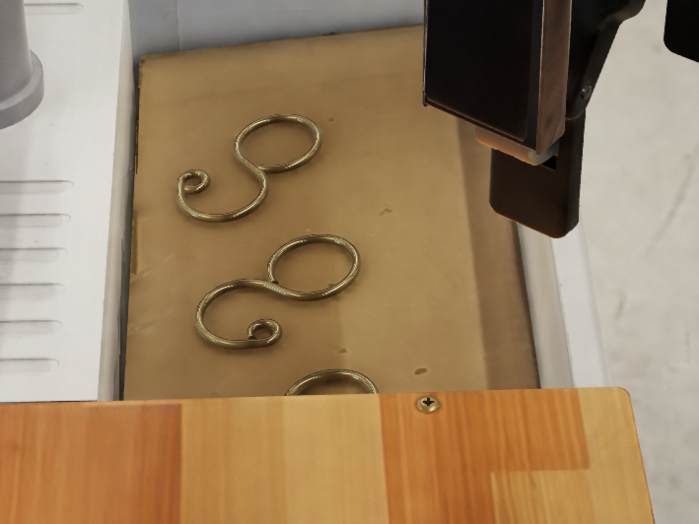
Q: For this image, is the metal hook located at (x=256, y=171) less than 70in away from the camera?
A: yes
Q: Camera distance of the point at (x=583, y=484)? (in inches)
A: Somewhere near 28.2in.
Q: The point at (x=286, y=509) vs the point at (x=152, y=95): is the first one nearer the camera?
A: yes
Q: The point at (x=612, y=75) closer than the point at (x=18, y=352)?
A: no
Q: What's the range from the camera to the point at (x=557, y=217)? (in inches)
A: About 22.6in from the camera.
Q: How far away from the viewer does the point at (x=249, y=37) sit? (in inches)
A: The point at (x=249, y=37) sits about 41.5in away.
